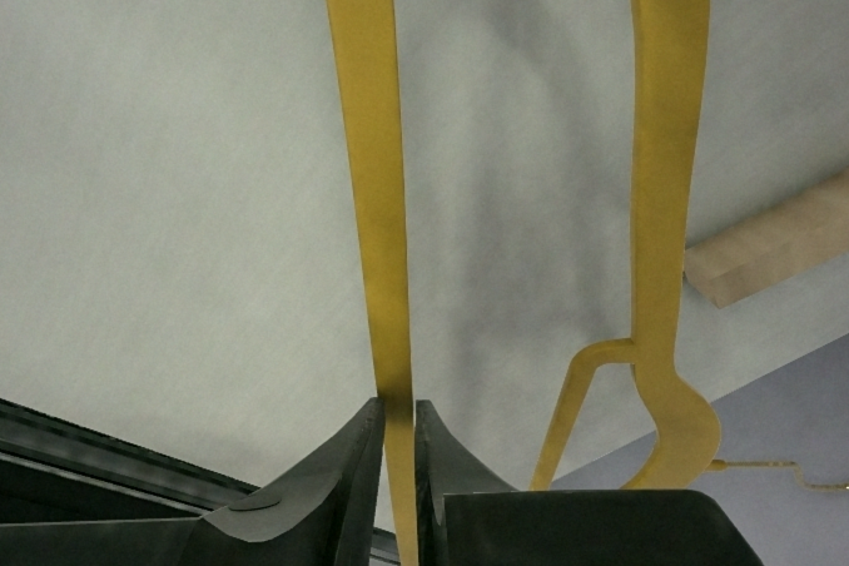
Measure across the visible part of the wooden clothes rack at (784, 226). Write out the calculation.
Physical span ≈ 2.8 cm
Opposite edges: (788, 197), (821, 263)
Apparent span = √((821 - 788)² + (263 - 197)²) = 74 px
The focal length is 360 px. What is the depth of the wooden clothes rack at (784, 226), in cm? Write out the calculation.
Distance from the camera = focal length · physical span / apparent span = 360 · 2.8 / 74 = 13.6 cm
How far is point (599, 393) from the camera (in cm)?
20.9
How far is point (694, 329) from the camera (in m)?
0.184
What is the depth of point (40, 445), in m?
0.211
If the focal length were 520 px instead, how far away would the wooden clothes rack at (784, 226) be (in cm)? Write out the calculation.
Distance from the camera = focal length · physical span / apparent span = 520 · 2.8 / 74 = 19.7 cm
